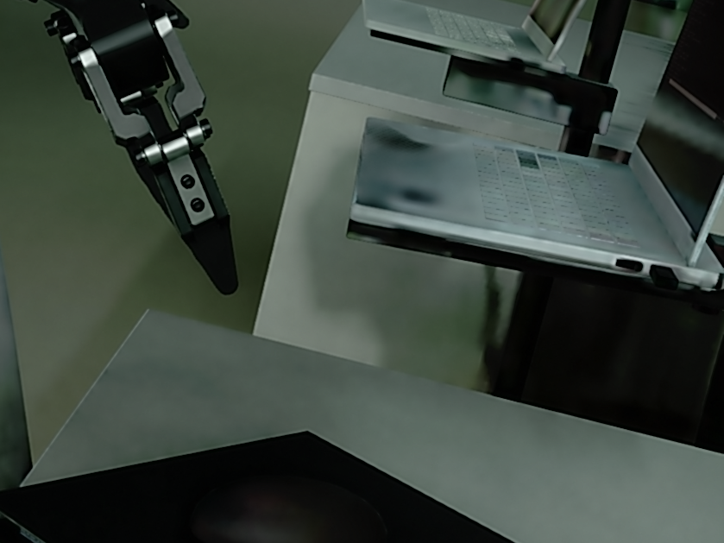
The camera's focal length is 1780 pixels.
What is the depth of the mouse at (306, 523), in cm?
86.2
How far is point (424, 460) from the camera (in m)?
1.11
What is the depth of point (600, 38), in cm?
231.3
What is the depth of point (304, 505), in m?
0.84
